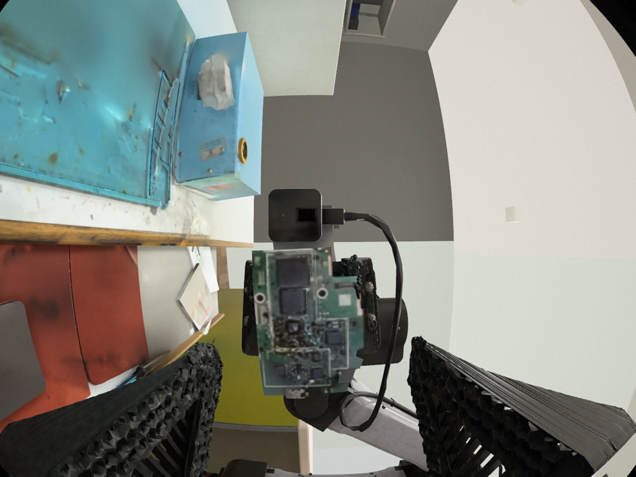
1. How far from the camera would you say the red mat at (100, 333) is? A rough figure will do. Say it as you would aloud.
twenty centimetres
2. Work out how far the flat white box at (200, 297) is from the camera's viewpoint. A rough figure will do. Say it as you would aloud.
forty-six centimetres
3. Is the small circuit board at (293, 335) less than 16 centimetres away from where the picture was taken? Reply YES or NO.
YES
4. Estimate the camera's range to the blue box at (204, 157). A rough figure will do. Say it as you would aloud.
thirty centimetres
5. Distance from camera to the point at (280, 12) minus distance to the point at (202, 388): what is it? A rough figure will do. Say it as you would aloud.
thirty-five centimetres
